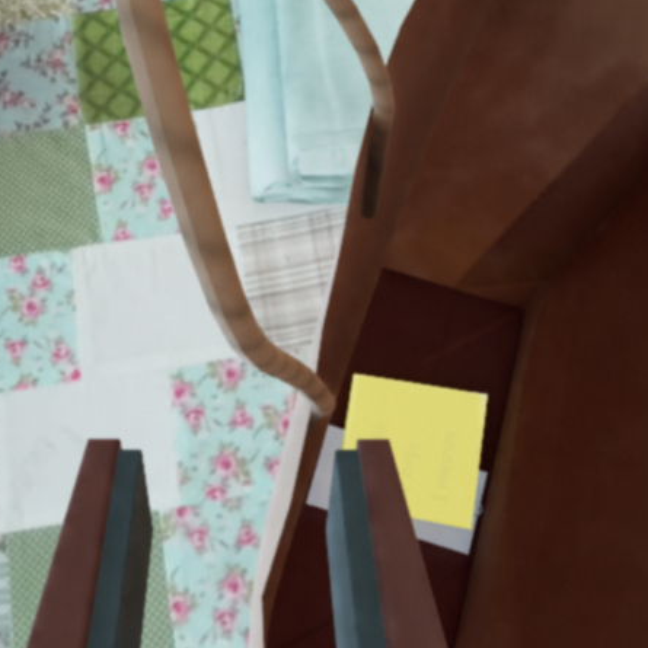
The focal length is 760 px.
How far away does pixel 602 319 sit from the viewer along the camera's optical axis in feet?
1.089

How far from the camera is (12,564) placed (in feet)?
1.379

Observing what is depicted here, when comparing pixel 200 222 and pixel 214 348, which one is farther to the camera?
pixel 214 348

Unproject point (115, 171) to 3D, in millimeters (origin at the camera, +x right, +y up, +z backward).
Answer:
(-135, 99, -481)

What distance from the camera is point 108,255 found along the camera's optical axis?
1.534ft

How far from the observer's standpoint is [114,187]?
18.85 inches

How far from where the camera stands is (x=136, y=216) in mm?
475

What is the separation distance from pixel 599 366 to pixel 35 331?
1.038 ft

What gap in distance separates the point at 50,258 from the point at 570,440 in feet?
1.043

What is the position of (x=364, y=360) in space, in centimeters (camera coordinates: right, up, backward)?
(2.3, -2.2, -45.8)

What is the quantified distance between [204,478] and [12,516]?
0.374 ft

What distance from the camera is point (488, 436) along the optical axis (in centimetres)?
45.1

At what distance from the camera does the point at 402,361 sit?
0.459 meters

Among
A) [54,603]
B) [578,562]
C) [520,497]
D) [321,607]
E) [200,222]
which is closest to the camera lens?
[200,222]

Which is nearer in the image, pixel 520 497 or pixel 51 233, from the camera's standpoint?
pixel 520 497

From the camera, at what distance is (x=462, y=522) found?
0.431 m

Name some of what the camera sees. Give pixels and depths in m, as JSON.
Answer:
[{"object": "white label tag", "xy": [427, 533], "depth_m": 0.432}]

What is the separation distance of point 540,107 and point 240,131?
0.927ft
